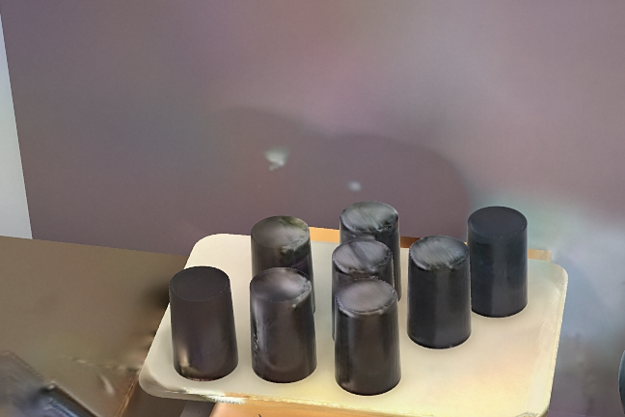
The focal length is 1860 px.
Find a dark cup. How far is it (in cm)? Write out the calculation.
Location: (505, 226)
Edge pixels: (496, 205), (496, 317)
Apparent size = 317 - 205 = 112 px
Physical size ≈ 12.2 cm
Depth = focal length · physical size / apparent size = 1860 · 12.2 / 112 = 202.6 cm
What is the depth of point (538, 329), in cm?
202.0
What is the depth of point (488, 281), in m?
2.016
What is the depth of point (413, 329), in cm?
200.2
